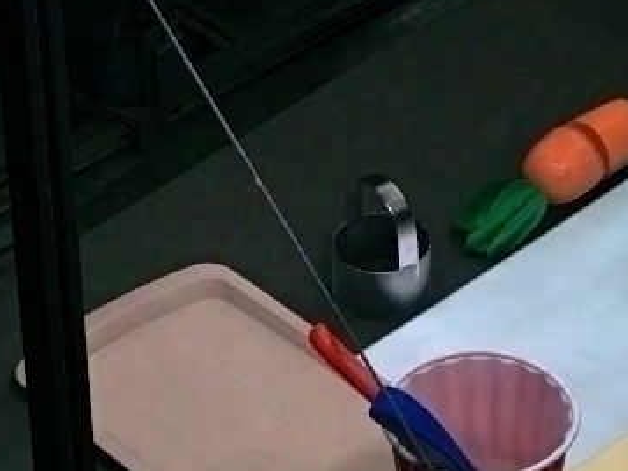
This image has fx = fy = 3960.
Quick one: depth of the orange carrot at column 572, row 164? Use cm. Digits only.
225
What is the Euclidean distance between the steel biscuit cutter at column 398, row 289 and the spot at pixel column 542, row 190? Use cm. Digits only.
12
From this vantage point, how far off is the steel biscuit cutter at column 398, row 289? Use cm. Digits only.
218
